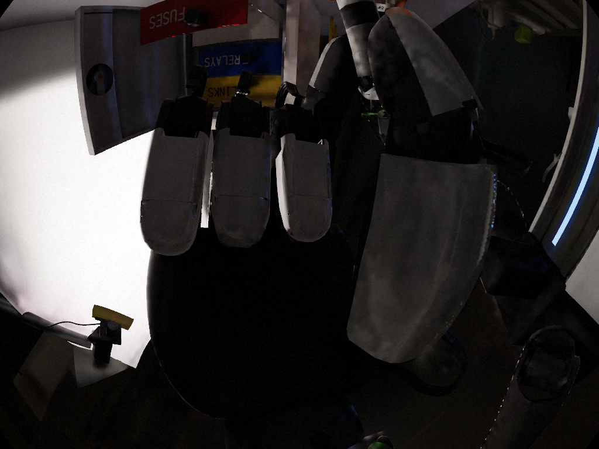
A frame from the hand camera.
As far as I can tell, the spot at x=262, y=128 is 8 cm from the camera.
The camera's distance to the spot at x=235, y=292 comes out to 8 cm.
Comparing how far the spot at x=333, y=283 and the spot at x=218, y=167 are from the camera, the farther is the spot at x=333, y=283.
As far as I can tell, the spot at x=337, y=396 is 7 cm from the camera.
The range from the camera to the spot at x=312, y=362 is 7 cm.
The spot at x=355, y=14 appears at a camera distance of 7 cm.
